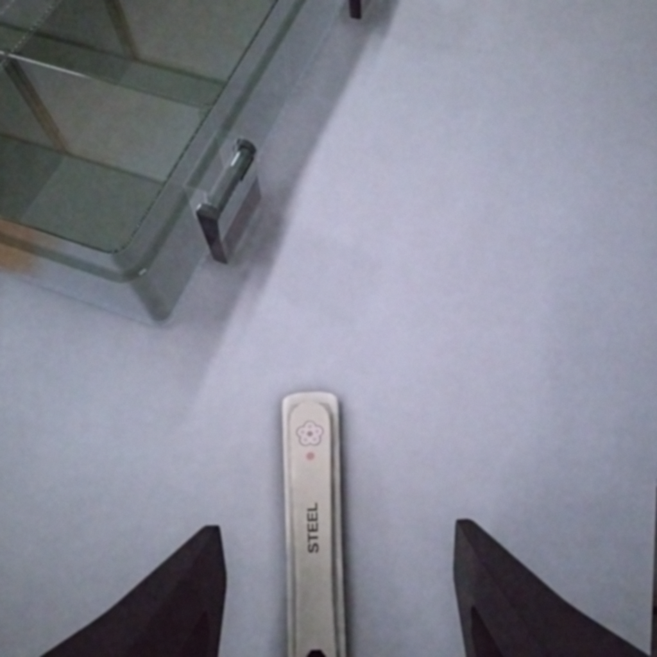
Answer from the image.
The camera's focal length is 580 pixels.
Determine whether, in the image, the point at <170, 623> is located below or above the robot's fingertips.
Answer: Below.
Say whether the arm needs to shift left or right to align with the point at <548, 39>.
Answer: Right.
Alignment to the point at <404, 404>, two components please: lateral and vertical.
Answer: Right by 2 cm / up by 0 cm.
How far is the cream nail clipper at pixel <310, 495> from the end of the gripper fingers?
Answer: 3 cm.
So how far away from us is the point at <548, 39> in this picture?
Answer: 22 cm.
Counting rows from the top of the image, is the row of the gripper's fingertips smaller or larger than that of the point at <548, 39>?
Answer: Larger.
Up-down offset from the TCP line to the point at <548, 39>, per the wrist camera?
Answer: Up by 10 cm.
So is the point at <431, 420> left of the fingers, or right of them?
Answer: Right.
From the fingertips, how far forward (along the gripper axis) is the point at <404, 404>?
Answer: 5 cm.
